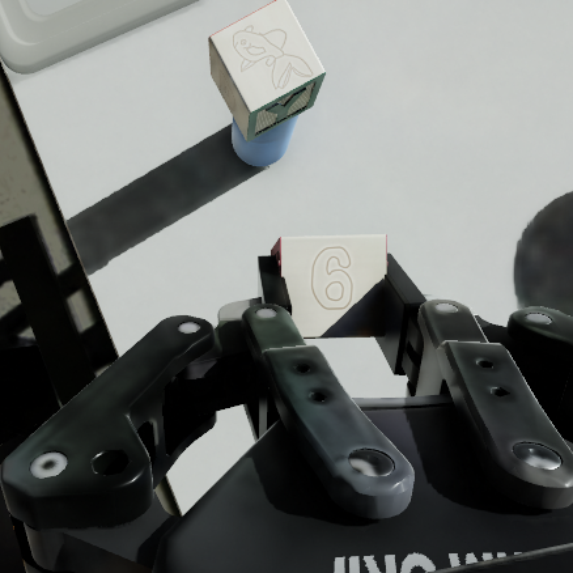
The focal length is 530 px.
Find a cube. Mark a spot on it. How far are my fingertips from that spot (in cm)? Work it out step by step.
Where the fingertips would meet: pixel (320, 284), depth ≈ 17.2 cm
Cube: pixel (279, 72), depth ≈ 18.2 cm
Forward = object depth − fingertip depth = 18.2 − 17.2 = 1.0 cm
Right of the fingertips ≈ -1.2 cm
Down from the fingertips ≈ -7.3 cm
Straight-line distance = √(forward² + right² + down²) = √(1.0² + (-1.2)² + (-7.3)²) = 7.5 cm
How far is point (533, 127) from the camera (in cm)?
26.9
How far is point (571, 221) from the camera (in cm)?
26.7
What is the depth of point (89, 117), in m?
0.28
